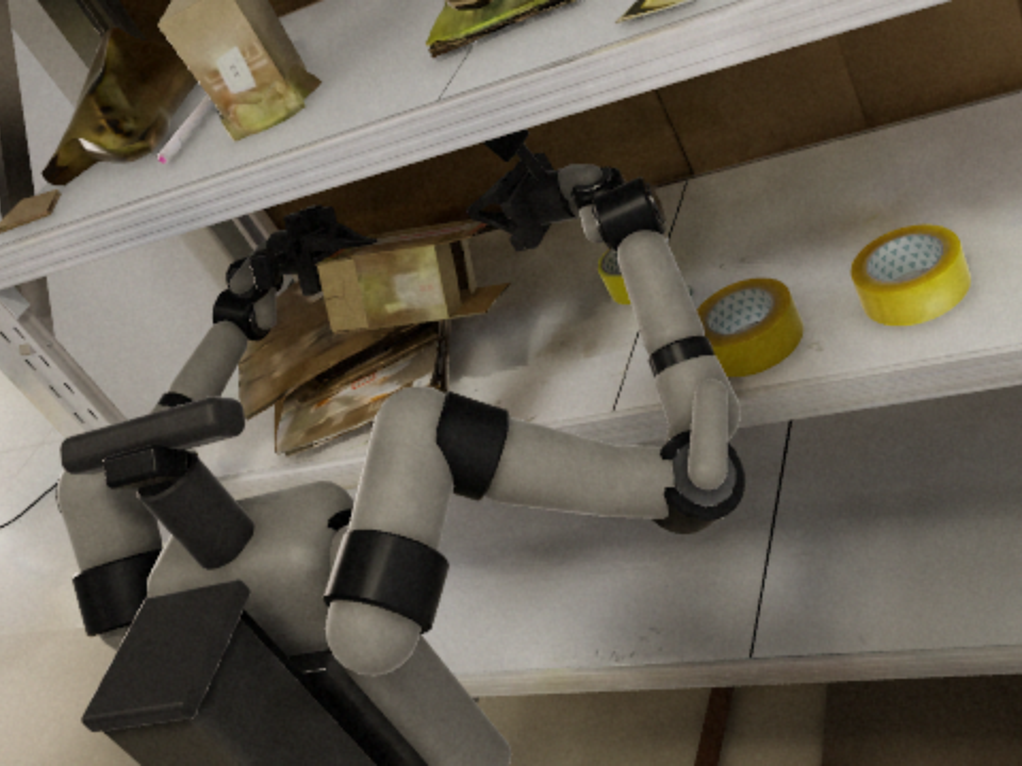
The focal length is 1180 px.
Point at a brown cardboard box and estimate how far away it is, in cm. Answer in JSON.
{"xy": [371, 284], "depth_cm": 138.0}
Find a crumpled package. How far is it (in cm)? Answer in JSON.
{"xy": [130, 88], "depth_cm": 156.9}
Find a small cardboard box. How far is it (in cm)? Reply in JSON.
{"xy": [239, 45], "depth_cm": 128.0}
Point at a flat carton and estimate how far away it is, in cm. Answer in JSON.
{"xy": [367, 403], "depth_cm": 156.7}
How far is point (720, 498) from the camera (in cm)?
109.1
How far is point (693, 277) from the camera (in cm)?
150.7
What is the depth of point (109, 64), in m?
1.575
